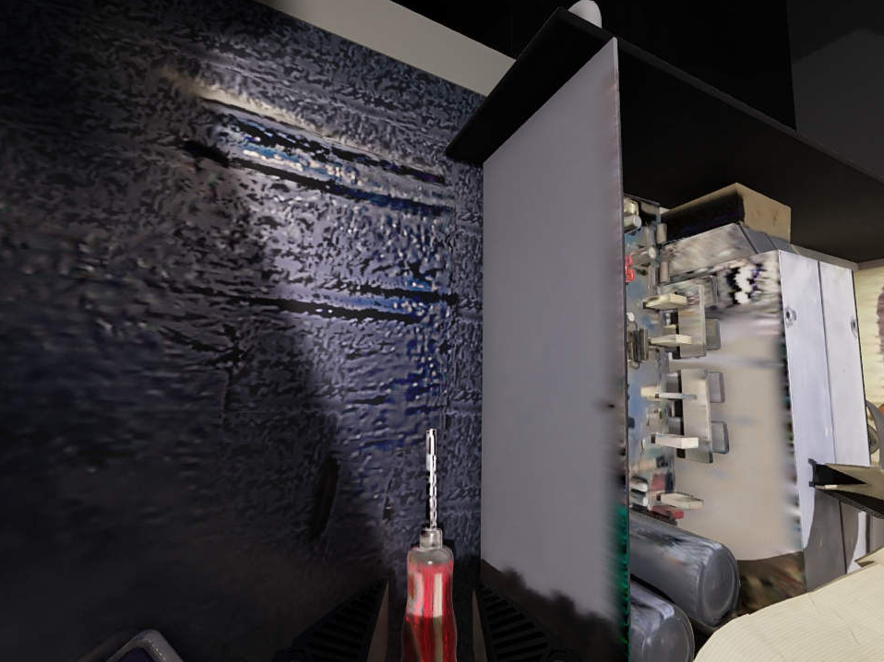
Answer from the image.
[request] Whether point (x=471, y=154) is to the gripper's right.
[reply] Yes
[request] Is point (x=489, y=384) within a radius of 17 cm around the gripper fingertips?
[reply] Yes
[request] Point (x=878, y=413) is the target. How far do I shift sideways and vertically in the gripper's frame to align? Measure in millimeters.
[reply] 244 right, 78 up
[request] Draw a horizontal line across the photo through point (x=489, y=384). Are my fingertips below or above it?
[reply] Below
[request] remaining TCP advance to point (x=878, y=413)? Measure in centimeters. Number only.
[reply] 4.1
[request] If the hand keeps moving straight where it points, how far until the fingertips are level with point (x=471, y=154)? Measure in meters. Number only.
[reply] 0.023
